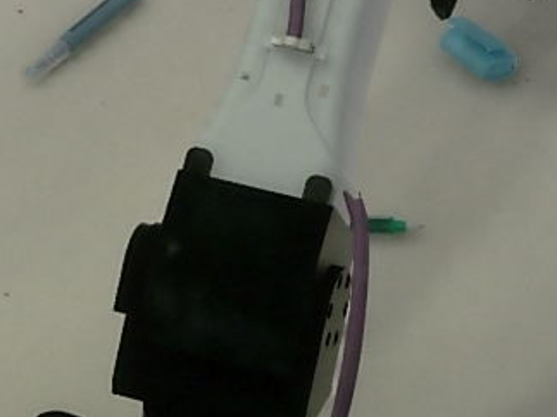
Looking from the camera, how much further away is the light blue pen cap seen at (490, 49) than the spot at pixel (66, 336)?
Approx. 0.23 m
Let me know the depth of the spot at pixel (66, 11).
Approx. 1.75 m
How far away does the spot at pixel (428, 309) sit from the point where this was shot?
Approx. 1.51 m
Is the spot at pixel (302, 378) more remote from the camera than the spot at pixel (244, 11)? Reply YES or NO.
NO
